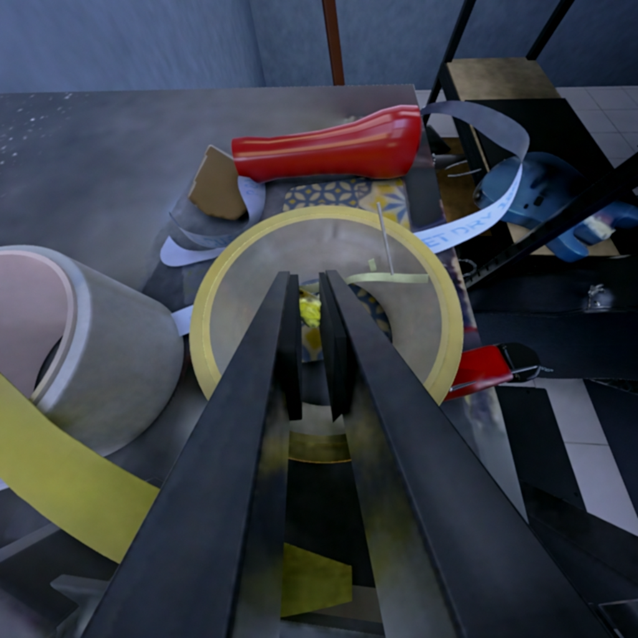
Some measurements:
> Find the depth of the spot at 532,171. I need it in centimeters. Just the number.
62.0
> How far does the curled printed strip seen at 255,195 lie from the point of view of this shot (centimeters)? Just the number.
14.2
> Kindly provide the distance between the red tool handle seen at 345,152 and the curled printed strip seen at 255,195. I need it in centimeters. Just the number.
7.0
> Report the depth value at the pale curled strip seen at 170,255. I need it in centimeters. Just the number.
13.4
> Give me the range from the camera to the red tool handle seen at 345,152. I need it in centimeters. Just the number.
13.0
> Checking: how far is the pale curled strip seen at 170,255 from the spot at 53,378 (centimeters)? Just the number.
10.0
